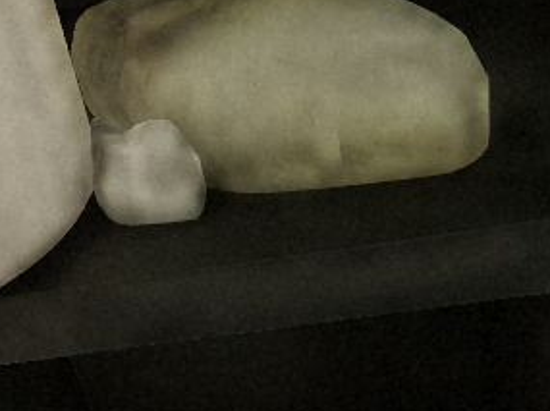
Could you estimate how far the small wad at [124, 188] is from the camera? No need to be exact. Reply in plain English.

Looks like 6 in.

is the surface at [56, 124] behind the surface at [383, 321] depth-wise
Write 1 for yes and 0 for no.

0

Guess how far the surface at [290, 114] is from the lens. No need to be exact. Reply in plain English.

6 in, roughly.

Tell me the distance between the camera and the surface at [147, 359]. No need to be exact. Reply in plain English.

Roughly 17 in from the viewpoint.

Estimate depth: the surface at [332, 273]. No need to be exact. Reply in plain English.

6 in.

I'd like the distance from the camera to the surface at [253, 182]. No need to be exact. Reply in plain English.

About 7 in.

How long would a straight line from the surface at [232, 116] to the small wad at [124, 188] be? No need to be exact. Reply in plain English.

About 1 in, straight-line.

depth of the surface at [232, 116]
No need to be exact. Reply in plain English.

The camera is 6 in from the surface at [232, 116].

